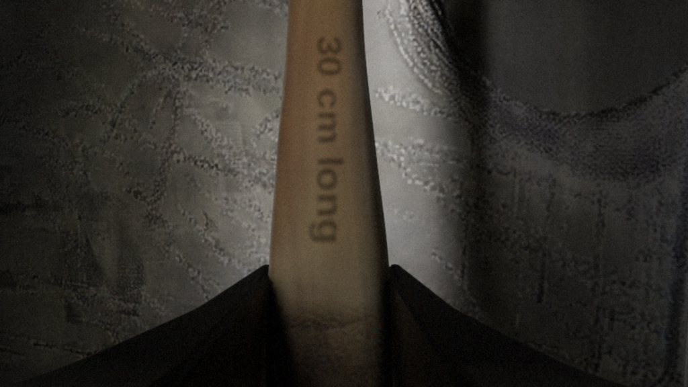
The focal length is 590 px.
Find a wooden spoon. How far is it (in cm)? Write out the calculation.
Location: (340, 239)
Edge pixels: (273, 193), (380, 193)
Apparent span = 380 - 273 = 107 px
Actual span ≈ 2.1 cm
Depth = focal length · actual span / apparent span = 590 · 2.1 / 107 = 11.6 cm
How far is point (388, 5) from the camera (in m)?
0.190
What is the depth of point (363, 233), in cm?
10.7
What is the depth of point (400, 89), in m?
0.188
